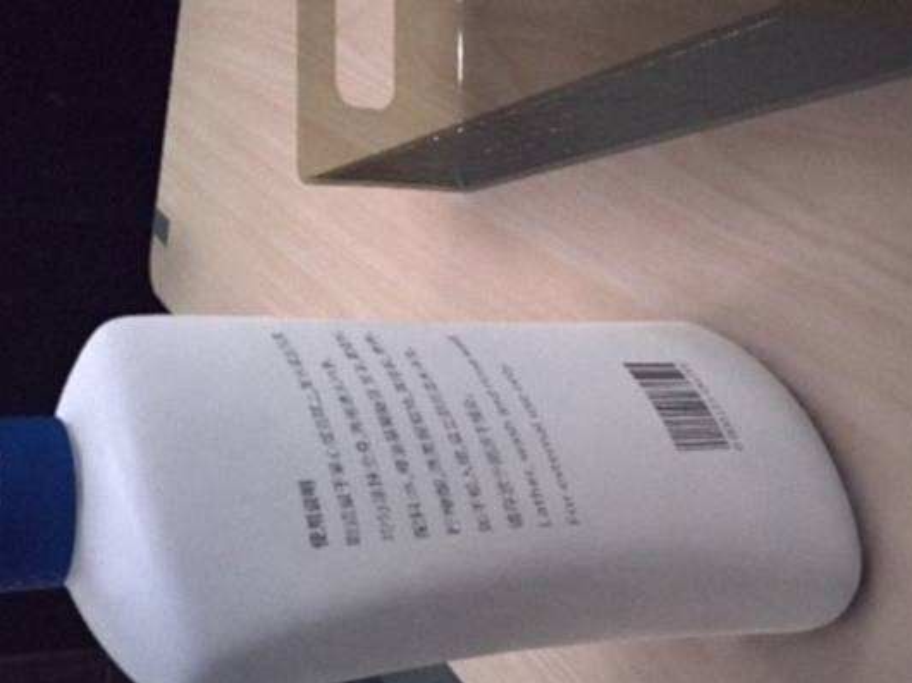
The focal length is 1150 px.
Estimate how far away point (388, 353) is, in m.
0.283
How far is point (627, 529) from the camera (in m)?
0.271
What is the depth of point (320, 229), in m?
0.626
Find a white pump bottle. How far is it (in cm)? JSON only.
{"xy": [610, 496], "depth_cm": 27.3}
